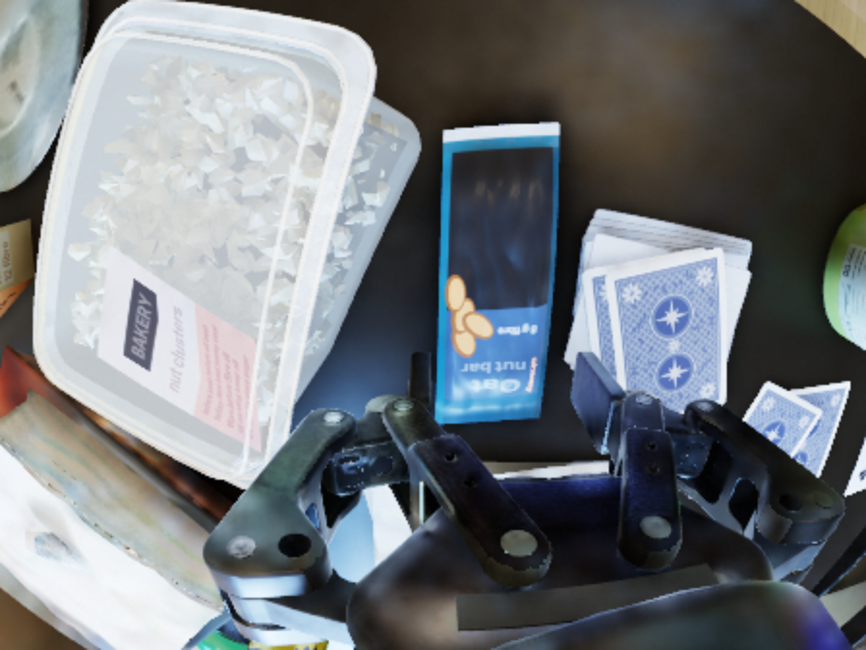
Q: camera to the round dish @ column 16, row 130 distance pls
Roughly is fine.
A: 18 centimeters
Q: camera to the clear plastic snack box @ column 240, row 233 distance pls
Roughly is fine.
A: 13 centimeters
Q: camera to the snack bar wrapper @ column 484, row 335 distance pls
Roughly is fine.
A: 20 centimeters
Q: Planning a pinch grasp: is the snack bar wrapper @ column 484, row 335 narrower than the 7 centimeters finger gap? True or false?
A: True
